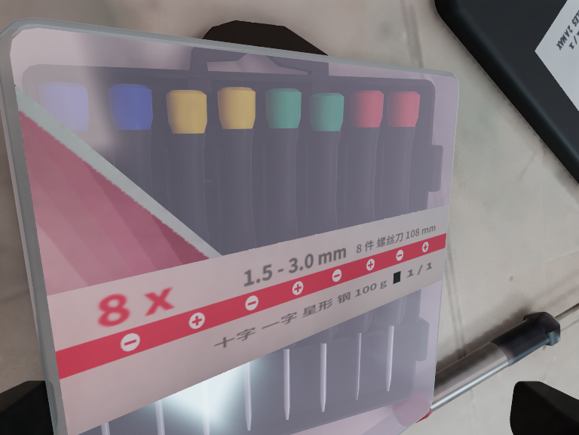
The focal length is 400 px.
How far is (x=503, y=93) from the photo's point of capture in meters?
0.156

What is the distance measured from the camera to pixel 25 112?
5.9 cm

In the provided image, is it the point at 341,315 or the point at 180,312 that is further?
the point at 341,315

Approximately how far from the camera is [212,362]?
0.287ft

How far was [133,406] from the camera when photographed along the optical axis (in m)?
0.078

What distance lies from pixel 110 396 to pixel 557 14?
183 millimetres

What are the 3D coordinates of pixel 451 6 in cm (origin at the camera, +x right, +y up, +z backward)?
(5.3, 6.9, -13.2)

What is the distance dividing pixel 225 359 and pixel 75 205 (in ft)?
0.150

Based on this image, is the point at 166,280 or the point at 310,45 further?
the point at 310,45

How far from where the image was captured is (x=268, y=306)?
0.094 m

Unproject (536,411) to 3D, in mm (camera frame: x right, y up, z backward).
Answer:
(42, -33, -69)

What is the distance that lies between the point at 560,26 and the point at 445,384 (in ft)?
0.470

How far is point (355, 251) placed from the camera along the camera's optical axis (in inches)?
4.35

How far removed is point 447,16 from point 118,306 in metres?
0.135

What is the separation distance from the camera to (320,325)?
0.107m

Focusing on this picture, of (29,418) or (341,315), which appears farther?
(341,315)

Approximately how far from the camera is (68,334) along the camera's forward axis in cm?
6.8
